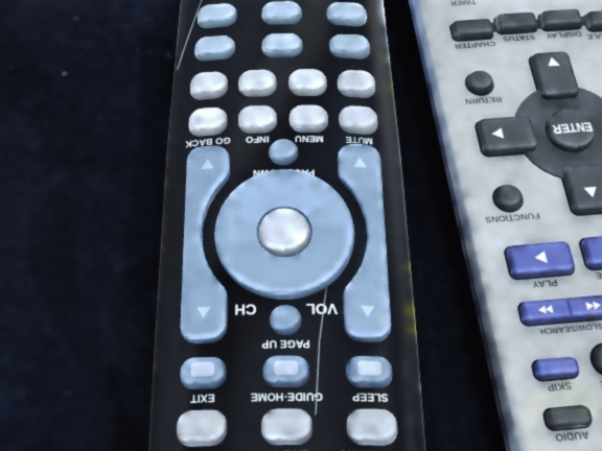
Input: Give the depth of pixel (470,138) relative to the camera. Report lengths in inches. Round it.
Output: 7 in
Input: what's the real distance pixel (258,410) to pixel (470,138)
Report lengths in inches. Round it.
Output: 3 in
Input: Tell me which of pixel (94,395) and pixel (258,410) sits nearer to the lens.
Output: Pixel (258,410)
Input: Distance of pixel (287,150) from the lens, in inches? Round it.
Output: 7 in
Input: Distance from camera to pixel (75,202): does it exceed 10 in? Write 1 for yes and 0 for no.
Output: 0
